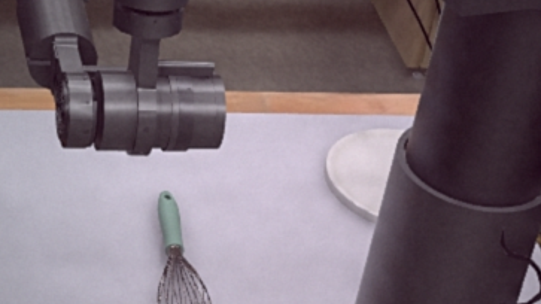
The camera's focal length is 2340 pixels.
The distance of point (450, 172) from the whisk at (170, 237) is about 57 cm.
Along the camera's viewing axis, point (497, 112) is 215 cm out.
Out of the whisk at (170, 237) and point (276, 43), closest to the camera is the whisk at (170, 237).
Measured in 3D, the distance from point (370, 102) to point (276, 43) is 131 cm.
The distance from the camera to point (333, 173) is 288 cm.
